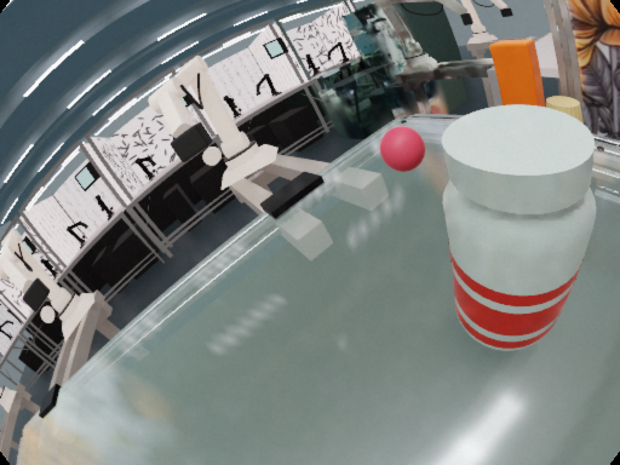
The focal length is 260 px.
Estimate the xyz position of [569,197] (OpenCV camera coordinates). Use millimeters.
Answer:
(78, -10, 50)

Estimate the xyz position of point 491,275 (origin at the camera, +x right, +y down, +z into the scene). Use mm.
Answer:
(68, 16, 81)

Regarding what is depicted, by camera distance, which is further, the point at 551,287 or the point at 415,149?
the point at 415,149

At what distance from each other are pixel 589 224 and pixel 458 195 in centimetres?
5.5

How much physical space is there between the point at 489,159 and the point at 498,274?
4.2 centimetres

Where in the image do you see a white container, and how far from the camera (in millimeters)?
(539, 237), 61 millimeters

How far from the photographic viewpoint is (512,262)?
0.227ft

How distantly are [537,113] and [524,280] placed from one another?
0.068 metres

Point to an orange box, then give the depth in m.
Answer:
(510,72), 0.194 m

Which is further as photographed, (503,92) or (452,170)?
(503,92)

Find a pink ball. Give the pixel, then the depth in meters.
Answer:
(394,151), 0.263 meters

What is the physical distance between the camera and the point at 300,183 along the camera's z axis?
37.9cm

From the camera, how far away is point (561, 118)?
0.061 m

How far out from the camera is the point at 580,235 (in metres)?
0.054

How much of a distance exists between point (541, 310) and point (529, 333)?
21mm

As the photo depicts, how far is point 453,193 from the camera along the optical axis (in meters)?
0.093

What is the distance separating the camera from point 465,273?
9.7 centimetres

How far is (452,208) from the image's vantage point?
9.3 cm

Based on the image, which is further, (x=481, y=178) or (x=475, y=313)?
(x=475, y=313)

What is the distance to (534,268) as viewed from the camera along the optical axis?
2.56 inches
